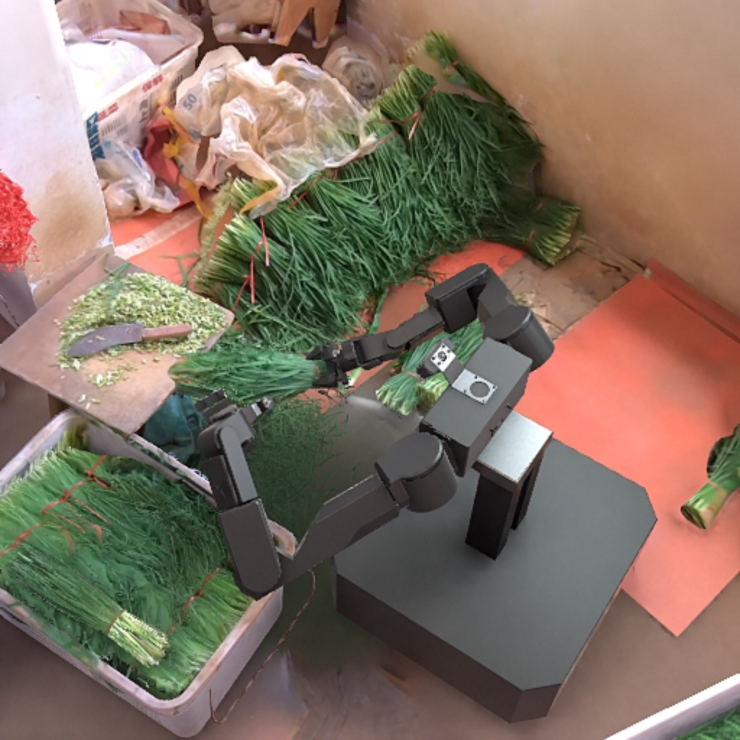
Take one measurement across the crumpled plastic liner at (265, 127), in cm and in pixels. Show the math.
Actual span ≈ 46.5 cm
Endpoints: (203, 165), (339, 83)
Span in pixels = √((339 − 203)² + (165 − 83)²) = 159 px
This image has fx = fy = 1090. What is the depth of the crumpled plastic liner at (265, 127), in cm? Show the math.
Distance = focal length × actual span ÷ span in pixels = 1090 × 46.5 ÷ 159 = 318.8 cm
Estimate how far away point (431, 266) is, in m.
3.344
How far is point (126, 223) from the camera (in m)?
3.415
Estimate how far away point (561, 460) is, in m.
2.666
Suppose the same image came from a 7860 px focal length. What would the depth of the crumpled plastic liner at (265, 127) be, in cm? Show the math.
Distance = focal length × actual span ÷ span in pixels = 7860 × 46.5 ÷ 159 = 2298.7 cm
